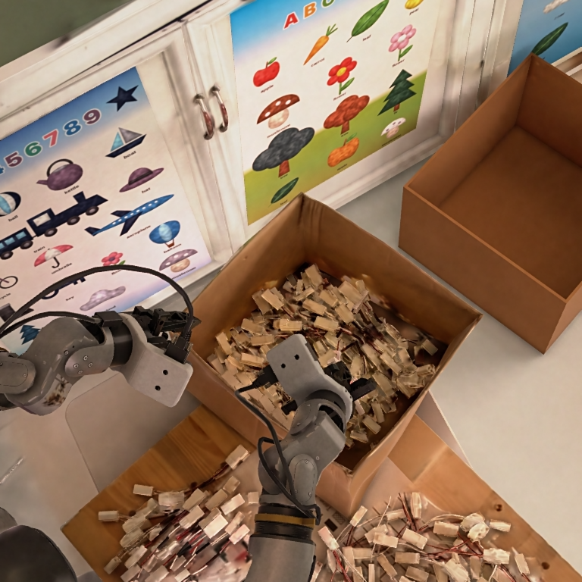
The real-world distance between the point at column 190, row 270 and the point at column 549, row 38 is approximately 0.95 m.
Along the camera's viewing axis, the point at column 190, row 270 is 2.33 m out.
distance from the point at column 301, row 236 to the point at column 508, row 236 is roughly 1.10 m
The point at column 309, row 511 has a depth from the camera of 1.13 m.
